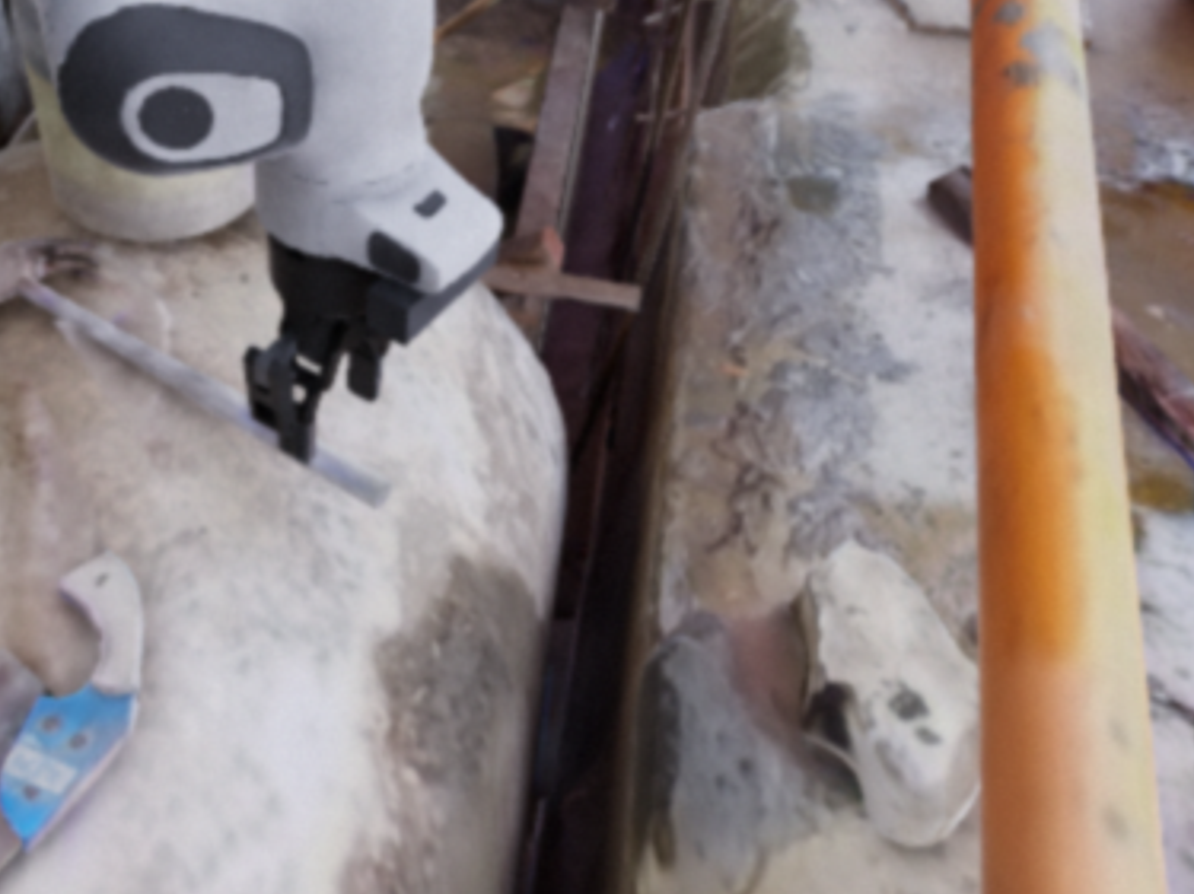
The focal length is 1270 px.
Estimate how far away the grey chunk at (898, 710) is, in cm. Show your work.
Physical size ≈ 19.7 cm
Endpoints: (802, 584), (970, 803)
Apparent size = √((970 − 802)² + (803 − 584)²) = 276 px
Depth = focal length × physical size / apparent size = 1270 × 19.7 / 276 = 90.6 cm
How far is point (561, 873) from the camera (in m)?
1.14
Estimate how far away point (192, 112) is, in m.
0.56
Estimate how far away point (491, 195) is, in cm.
205.8
